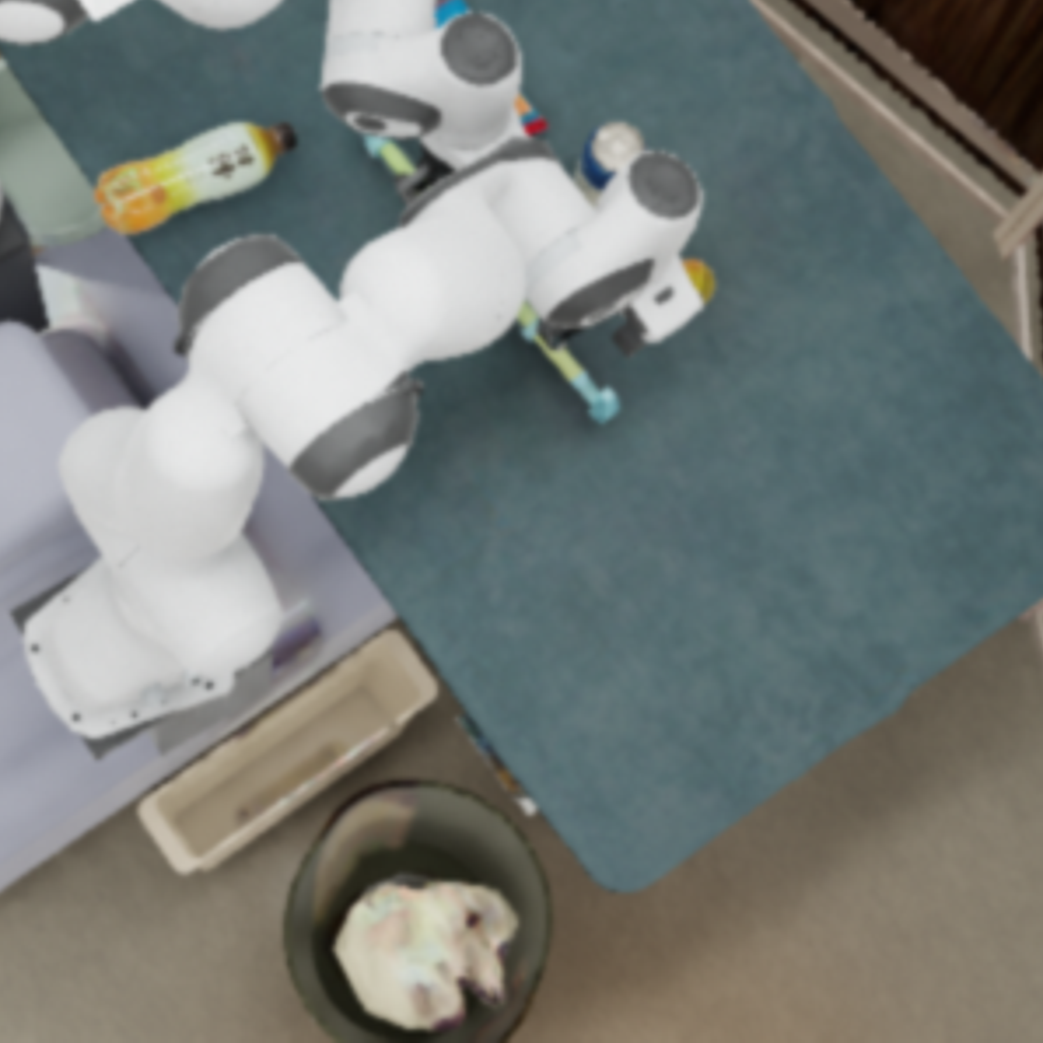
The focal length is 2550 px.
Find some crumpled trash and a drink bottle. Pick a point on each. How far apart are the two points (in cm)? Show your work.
Crumpled trash: at (390, 929), depth: about 296.7 cm
Drink bottle: at (169, 194), depth: about 262.1 cm
Gap across the image: about 85.0 cm
Depth gap = 296.7 - 262.1 = 34.6 cm
Total distance = sqrt(gap across the image^2 + depth gap^2) = sqrt(85.0^2 + 34.6^2) = 91.8 cm
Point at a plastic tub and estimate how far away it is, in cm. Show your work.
Pixel: (236, 771)
Opposite edges: (159, 846), (423, 661)
Size in pixels = sqrt((423 - 159)^2 + (846 - 661)^2) = 322 px
Real size: about 37.6 cm
Depth = focal length * real size / size in pixels = 2550 * 37.6 / 322 = 297.8 cm
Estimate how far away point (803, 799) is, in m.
3.30
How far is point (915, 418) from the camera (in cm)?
270.6
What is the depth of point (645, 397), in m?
2.68
